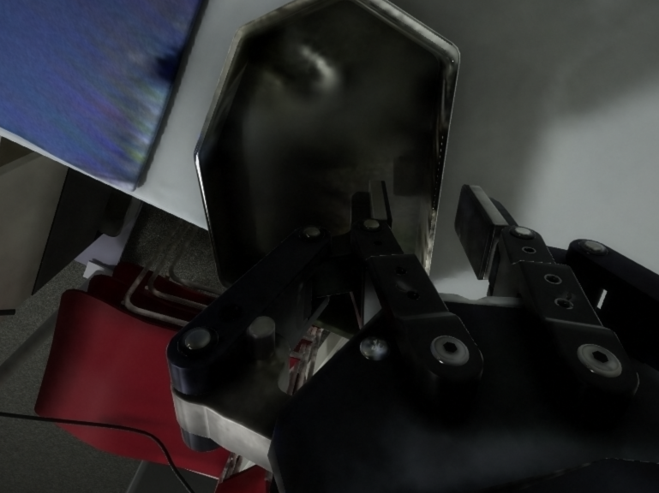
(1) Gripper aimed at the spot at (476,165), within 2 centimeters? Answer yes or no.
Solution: No
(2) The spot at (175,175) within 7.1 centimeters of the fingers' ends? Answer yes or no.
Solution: No
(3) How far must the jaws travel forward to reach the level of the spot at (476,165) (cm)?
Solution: 5 centimeters
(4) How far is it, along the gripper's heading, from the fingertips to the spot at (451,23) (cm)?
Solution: 5 centimeters
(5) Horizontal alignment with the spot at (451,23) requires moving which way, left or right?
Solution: Right
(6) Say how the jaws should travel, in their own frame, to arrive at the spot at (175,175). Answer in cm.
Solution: Left: 13 centimeters; down: 1 centimeter; forward: 5 centimeters
